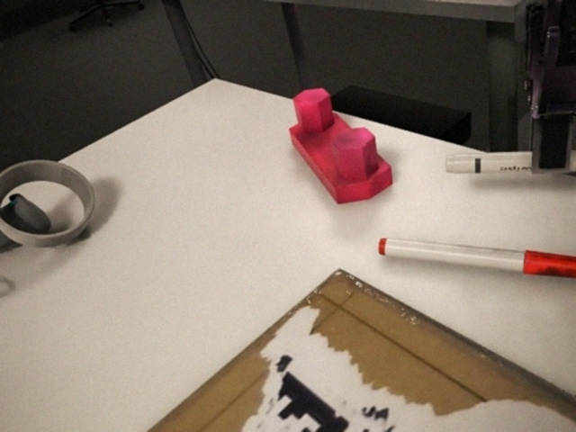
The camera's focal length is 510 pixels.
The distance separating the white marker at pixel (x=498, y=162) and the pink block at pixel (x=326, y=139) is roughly 190 mm.
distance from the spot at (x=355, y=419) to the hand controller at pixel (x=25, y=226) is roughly 360 mm
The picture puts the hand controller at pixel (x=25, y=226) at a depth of 481 mm.
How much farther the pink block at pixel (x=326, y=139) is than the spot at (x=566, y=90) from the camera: 215 mm.
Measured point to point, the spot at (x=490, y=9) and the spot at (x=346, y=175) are 432 mm apart.
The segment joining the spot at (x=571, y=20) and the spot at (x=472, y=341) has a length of 188 mm.
